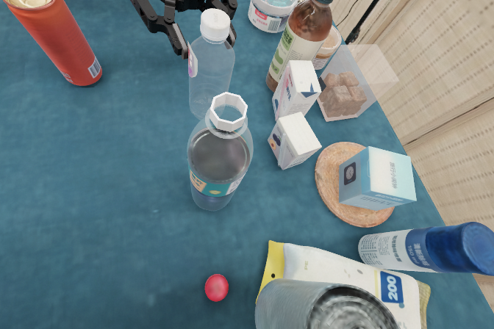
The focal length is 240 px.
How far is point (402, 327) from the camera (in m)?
0.300
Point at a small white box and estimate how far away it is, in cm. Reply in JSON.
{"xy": [295, 146], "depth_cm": 33.3}
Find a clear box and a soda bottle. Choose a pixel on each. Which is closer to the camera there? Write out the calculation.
Clear box: at (335, 86), depth ~ 42.1 cm
Soda bottle: at (222, 164), depth ~ 18.6 cm
Comparison: 18.6 < 42.1
Closer: soda bottle
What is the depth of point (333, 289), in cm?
15.7
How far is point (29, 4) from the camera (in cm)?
27.4
